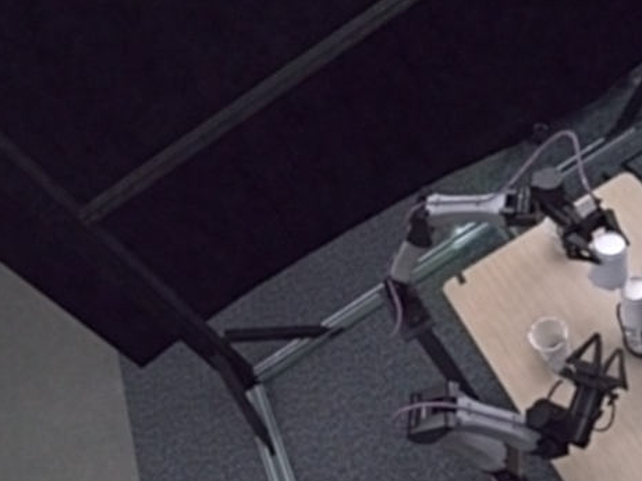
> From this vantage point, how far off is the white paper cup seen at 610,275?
About 157 cm
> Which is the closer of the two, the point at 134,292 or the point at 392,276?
The point at 392,276
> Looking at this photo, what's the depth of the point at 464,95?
About 315 cm
